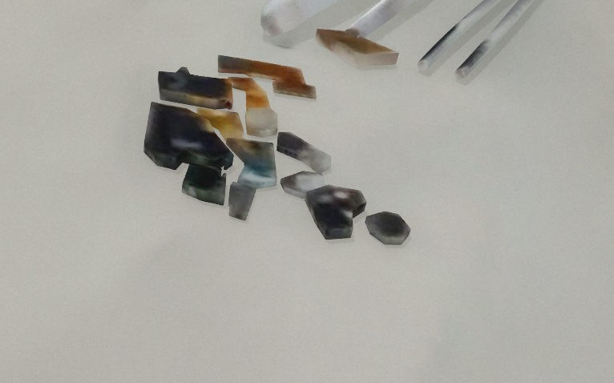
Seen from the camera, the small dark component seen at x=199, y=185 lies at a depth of 22 cm.
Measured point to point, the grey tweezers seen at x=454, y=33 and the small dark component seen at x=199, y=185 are 11 cm apart.
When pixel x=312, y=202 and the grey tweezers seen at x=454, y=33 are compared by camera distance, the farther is the grey tweezers seen at x=454, y=33.
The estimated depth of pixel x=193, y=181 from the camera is 22 cm.
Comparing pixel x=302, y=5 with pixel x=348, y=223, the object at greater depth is pixel x=302, y=5.
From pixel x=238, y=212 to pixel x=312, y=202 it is 2 cm.
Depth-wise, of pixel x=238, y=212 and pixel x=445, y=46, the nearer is pixel x=238, y=212.
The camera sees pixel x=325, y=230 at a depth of 22 cm.
